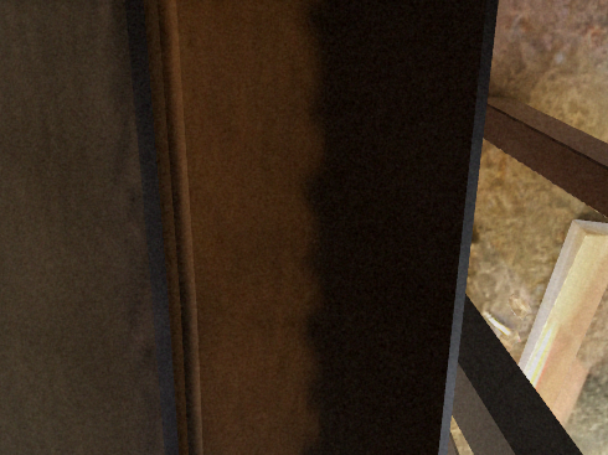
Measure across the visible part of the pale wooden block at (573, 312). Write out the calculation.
Real size ≈ 6.8 cm
Endpoints: (542, 298), (591, 320)
Size in the image = √((591 - 542)² + (320 - 298)²) = 54 px
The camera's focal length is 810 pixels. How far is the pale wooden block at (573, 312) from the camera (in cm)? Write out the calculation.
Distance = focal length × real size / size in the image = 810 × 6.8 / 54 = 102.0 cm
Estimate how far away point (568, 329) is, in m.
1.06
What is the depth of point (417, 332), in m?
0.05
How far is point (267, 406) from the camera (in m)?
0.06
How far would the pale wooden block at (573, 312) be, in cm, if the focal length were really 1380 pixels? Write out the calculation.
Distance = focal length × real size / size in the image = 1380 × 6.8 / 54 = 173.8 cm
